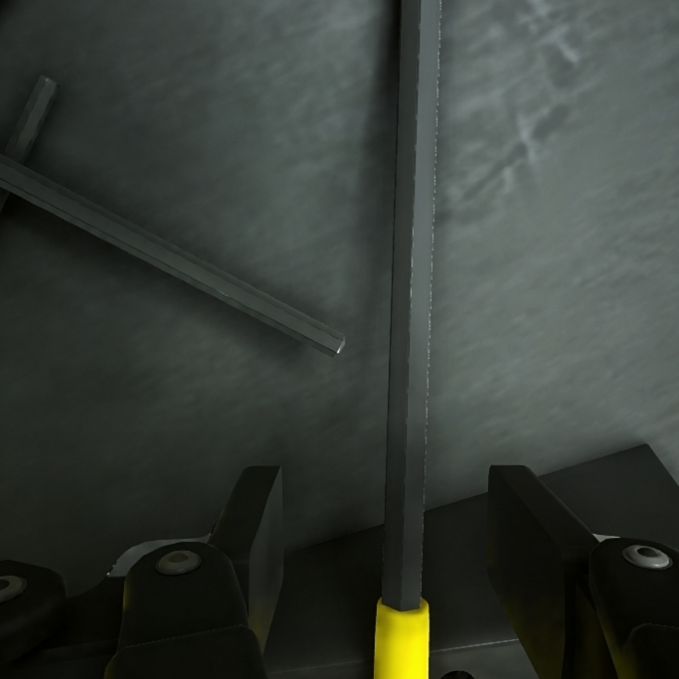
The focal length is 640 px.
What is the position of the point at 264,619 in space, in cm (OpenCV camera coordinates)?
(-1.1, 4.3, 9.9)

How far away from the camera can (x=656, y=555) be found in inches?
2.87

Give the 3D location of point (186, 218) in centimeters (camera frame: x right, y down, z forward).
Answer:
(-3.3, -2.6, 13.7)

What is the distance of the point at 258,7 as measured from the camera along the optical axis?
5.01 inches

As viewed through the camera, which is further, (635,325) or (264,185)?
(635,325)

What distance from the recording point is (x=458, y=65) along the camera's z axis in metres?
0.138

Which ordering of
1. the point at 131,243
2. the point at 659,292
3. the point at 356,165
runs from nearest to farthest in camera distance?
the point at 131,243 < the point at 356,165 < the point at 659,292

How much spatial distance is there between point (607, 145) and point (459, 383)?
6.7 centimetres

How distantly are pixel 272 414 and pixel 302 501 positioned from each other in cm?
2.6

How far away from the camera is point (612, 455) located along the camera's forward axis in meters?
0.177

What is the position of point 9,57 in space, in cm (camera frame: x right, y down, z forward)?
(-6.4, -5.4, 12.1)

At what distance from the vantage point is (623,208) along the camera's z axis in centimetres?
15.7

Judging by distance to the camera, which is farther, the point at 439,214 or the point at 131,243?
the point at 439,214

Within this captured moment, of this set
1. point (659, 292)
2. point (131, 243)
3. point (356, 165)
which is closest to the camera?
point (131, 243)

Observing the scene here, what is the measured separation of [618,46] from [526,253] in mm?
51

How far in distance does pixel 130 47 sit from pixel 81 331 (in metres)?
0.060

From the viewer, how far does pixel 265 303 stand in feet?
0.416

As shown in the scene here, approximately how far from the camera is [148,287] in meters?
0.140

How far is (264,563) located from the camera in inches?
3.94

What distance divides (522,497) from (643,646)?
0.161 feet

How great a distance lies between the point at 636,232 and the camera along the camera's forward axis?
0.159 meters

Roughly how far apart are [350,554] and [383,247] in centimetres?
7.8
